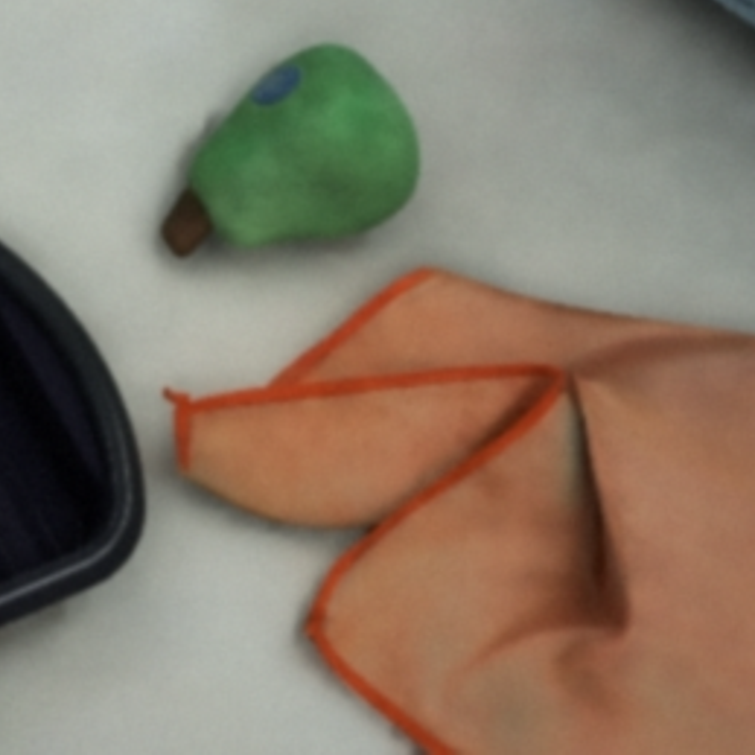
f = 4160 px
Q1. What does the green plush toy @ (319, 132) measure across? (in meters)
A1. 0.08 m.

Q2. Work out how far the green plush toy @ (319, 132) is from the camera's viewpoint. (in meters)
A2. 1.47 m.

